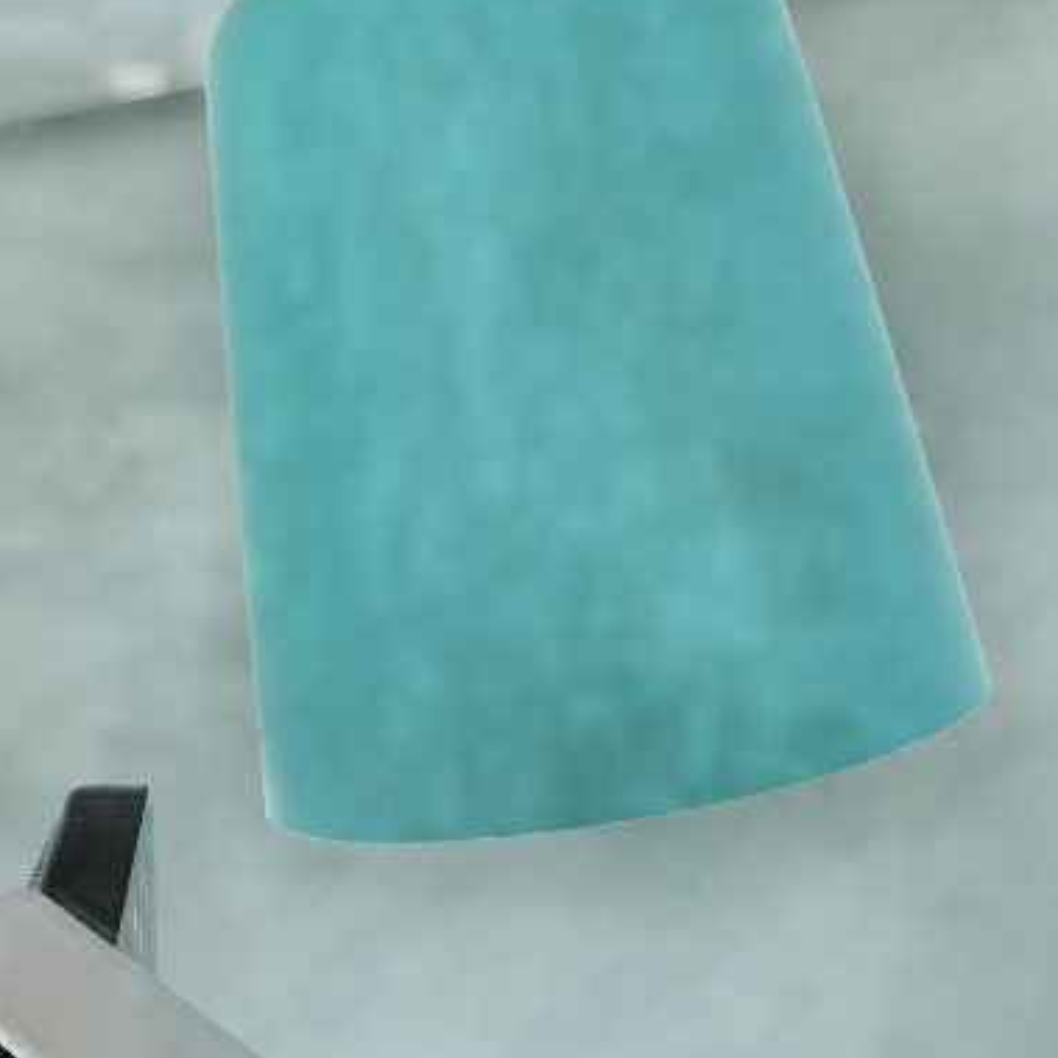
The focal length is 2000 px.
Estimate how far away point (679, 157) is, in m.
0.177
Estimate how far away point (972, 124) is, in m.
0.256
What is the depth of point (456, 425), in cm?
17.6
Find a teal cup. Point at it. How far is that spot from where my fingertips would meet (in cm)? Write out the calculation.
Where the fingertips would meet: at (680, 839), depth: about 17.2 cm
Teal cup: at (582, 213), depth: about 17.5 cm
Forward = object depth - fingertip depth = 17.5 - 17.2 = 0.3 cm
Right of the fingertips: about -0.8 cm
Down from the fingertips: about -5.4 cm
Straight-line distance = sqrt(forward^2 + right^2 + down^2) = sqrt(0.3^2 + (-0.8)^2 + (-5.4)^2) = 5.5 cm
